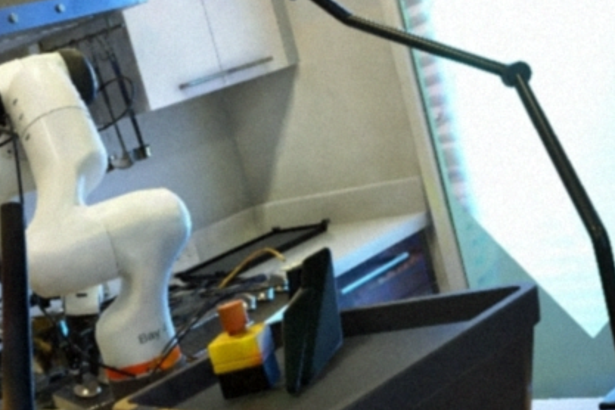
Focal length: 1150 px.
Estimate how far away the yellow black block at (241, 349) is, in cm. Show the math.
Physical size ~ 11.7 cm
Edges: (231, 302), (251, 393)
Size in the image = sqrt((251 - 231)**2 + (393 - 302)**2) = 93 px
Distance from the camera = focal length * physical size / size in the image = 1150 * 11.7 / 93 = 144.7 cm
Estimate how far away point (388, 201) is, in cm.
338.5
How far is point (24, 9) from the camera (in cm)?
250.9
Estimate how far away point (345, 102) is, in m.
3.388
